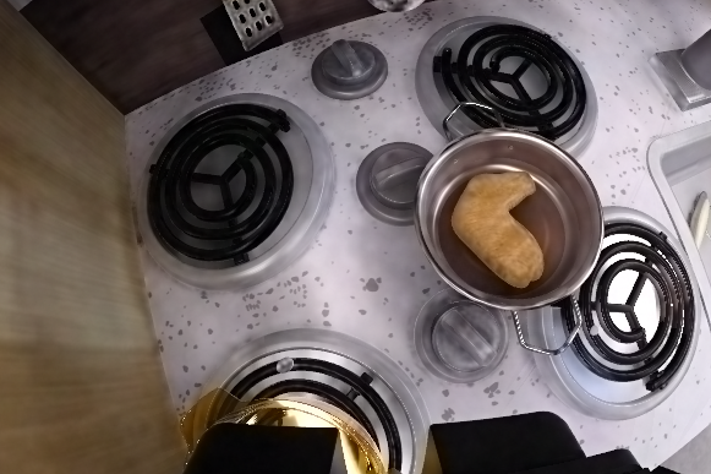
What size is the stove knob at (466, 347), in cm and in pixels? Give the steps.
Real span ≈ 3.5 cm
Edges: (466, 305), (466, 372)
Span in pixels = 372 − 305 = 67 px
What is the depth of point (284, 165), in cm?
21.3
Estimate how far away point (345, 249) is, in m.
0.218
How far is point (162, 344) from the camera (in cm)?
21.2
